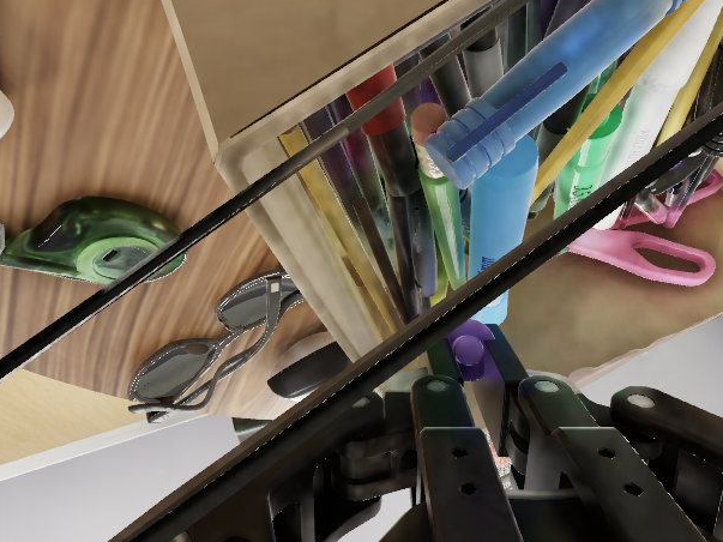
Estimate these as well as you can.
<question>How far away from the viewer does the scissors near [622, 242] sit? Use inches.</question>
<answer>10.7</answer>
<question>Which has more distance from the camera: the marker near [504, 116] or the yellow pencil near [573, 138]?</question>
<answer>yellow pencil</answer>
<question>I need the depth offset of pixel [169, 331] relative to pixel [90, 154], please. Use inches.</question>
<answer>3.9</answer>
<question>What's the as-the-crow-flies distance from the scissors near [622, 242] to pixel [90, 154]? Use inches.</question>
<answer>9.4</answer>
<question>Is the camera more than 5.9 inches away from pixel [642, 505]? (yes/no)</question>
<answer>no</answer>
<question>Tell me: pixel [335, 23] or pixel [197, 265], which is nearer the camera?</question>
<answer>pixel [335, 23]</answer>
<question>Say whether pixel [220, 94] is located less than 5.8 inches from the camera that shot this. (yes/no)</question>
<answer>yes</answer>
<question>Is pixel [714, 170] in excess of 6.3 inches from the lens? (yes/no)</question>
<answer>yes</answer>
